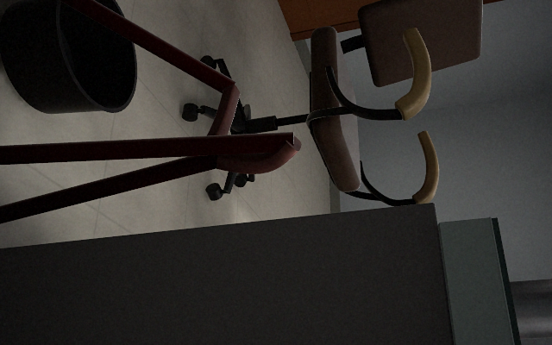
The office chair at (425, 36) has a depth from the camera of 1.97 m.
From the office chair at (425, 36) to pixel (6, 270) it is 1.74 m.
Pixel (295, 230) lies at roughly 0.49 m from the camera.
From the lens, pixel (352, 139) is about 1.91 m away.
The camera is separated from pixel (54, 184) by 1.15 m.
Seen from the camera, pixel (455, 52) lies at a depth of 2.06 m.
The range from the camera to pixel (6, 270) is 0.56 m.
